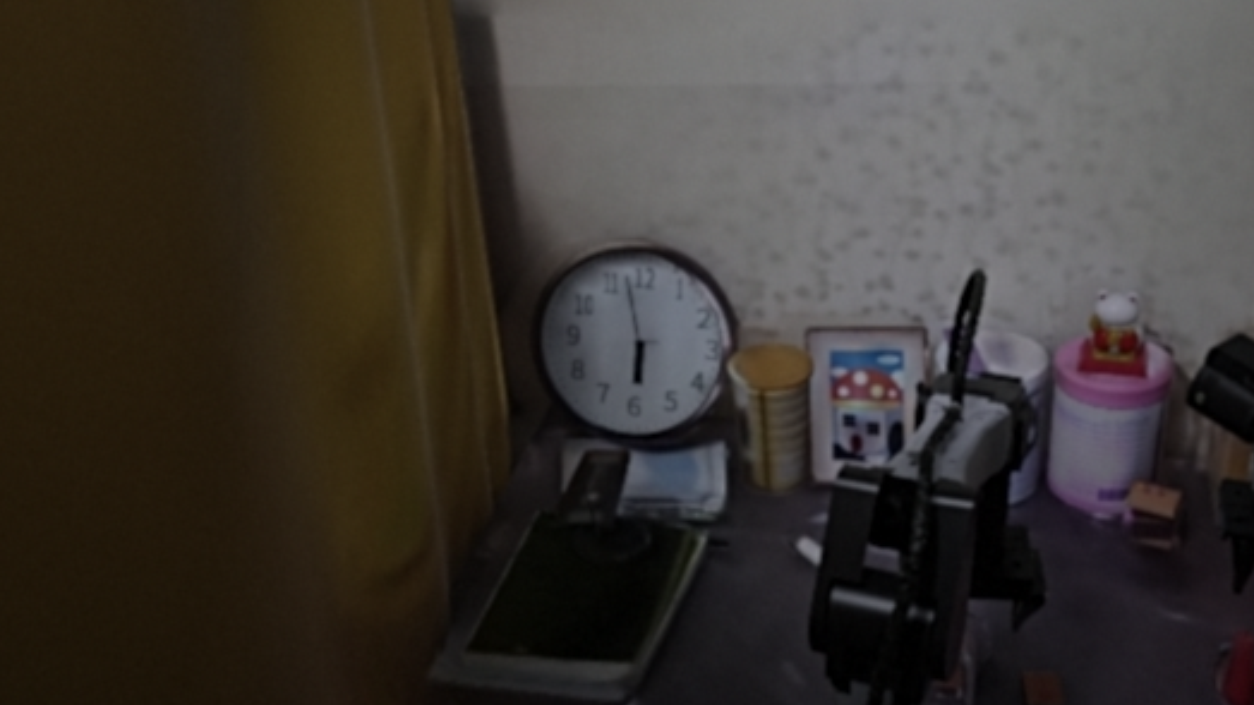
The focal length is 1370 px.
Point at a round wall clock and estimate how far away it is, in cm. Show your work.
Location: (655, 305)
Edge pixels: (530, 335), (738, 341)
Span in pixels = sqrt((738 - 530)**2 + (341 - 335)**2) = 208 px
Real span ~ 27.6 cm
Distance from the camera = focal length * real span / span in pixels = 1370 * 27.6 / 208 = 181.8 cm
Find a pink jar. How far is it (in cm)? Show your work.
Location: (1130, 449)
Edge pixels: (1050, 445), (1159, 457)
Span in pixels = sqrt((1159 - 1050)**2 + (457 - 445)**2) = 110 px
Real span ~ 12.4 cm
Distance from the camera = focal length * real span / span in pixels = 1370 * 12.4 / 110 = 154.4 cm
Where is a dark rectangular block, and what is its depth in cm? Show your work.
Location: (598, 502)
Edge pixels: (583, 453), (610, 565)
Span in pixels = sqrt((610 - 583)**2 + (565 - 453)**2) = 115 px
Real span ~ 13.1 cm
Distance from the camera = focal length * real span / span in pixels = 1370 * 13.1 / 115 = 156.1 cm
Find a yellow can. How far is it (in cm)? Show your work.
Location: (778, 437)
Edge pixels: (739, 437), (807, 437)
Span in pixels = 807 - 739 = 68 px
Real span ~ 8.3 cm
Distance from the camera = focal length * real span / span in pixels = 1370 * 8.3 / 68 = 167.2 cm
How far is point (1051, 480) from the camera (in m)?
1.654
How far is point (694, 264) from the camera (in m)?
1.717
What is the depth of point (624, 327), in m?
1.760
